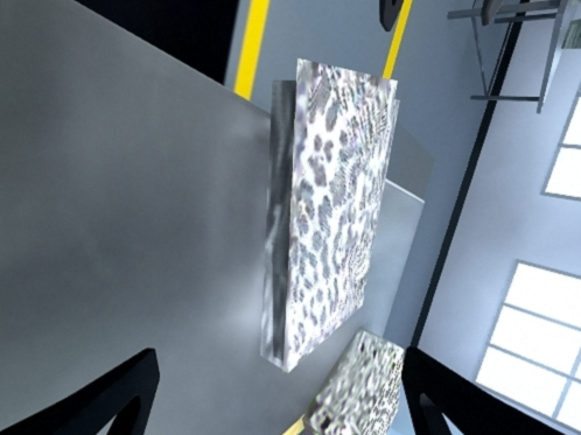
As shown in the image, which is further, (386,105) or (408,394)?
(386,105)

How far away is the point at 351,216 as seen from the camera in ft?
0.789

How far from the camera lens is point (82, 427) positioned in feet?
0.222

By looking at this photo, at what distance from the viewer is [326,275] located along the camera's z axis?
231 mm

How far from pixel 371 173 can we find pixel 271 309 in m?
0.130

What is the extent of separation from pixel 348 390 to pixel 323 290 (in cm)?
19.7

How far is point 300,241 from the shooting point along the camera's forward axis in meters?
0.192

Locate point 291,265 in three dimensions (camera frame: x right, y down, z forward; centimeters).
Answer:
(0.1, 3.0, 19.0)

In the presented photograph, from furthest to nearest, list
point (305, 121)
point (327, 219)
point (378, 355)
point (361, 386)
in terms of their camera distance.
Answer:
point (378, 355)
point (361, 386)
point (327, 219)
point (305, 121)

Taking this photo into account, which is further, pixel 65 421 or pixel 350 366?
pixel 350 366

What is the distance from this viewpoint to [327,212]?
0.686ft

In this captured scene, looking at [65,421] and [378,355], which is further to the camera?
[378,355]

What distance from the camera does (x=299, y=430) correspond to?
1.133 ft

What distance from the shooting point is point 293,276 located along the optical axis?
0.640 feet

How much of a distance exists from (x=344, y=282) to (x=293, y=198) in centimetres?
11.8

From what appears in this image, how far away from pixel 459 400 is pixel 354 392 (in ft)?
1.064

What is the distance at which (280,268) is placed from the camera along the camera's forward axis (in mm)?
208

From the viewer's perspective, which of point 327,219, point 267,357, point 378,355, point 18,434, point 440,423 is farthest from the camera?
point 378,355

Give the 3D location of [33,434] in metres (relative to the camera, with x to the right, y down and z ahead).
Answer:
(-0.050, 0.043, 0.059)

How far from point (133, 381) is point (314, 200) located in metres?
0.134

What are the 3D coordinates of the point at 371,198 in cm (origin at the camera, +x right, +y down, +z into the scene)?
(6.8, -1.5, 26.3)

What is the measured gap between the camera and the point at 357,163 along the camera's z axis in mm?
227
